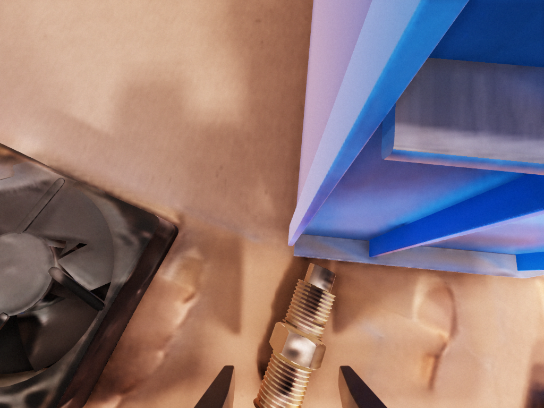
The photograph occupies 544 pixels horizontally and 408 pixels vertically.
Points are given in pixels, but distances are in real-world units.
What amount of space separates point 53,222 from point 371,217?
0.133 meters

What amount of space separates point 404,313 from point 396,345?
0.049 ft

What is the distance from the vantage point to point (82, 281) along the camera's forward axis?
11.6 centimetres

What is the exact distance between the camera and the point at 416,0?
0.016 metres

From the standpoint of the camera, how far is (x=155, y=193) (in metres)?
0.150

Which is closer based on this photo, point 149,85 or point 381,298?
point 381,298

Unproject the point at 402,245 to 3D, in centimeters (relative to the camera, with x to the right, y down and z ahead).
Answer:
(4.6, 1.4, 9.6)

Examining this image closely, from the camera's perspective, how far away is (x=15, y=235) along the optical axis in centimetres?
12.0

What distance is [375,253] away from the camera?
12.3 cm

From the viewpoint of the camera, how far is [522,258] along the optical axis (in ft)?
0.421

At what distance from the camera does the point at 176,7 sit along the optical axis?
0.601 feet

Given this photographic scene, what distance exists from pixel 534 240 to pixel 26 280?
0.198 meters

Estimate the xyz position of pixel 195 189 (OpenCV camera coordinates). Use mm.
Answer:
(-42, -8, 151)

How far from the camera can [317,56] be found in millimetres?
111

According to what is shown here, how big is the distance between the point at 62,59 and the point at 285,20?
14.3 cm

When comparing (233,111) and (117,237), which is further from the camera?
(233,111)

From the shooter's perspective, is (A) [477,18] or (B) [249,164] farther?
(B) [249,164]
